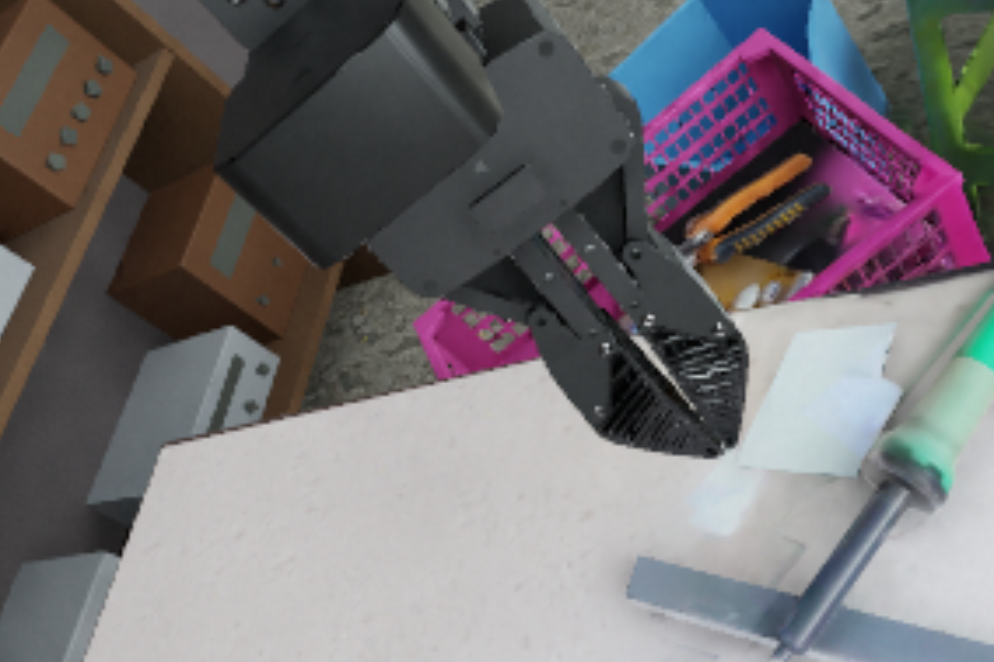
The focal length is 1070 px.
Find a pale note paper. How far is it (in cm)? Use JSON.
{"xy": [824, 394], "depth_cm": 44.9}
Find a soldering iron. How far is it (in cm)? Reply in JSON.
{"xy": [929, 436], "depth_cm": 38.3}
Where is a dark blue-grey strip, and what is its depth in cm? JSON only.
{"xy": [943, 660], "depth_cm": 35.6}
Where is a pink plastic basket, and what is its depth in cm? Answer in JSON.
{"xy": [946, 218], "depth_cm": 75.5}
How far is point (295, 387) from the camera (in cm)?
182.1
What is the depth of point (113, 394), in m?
1.964
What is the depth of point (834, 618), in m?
0.386
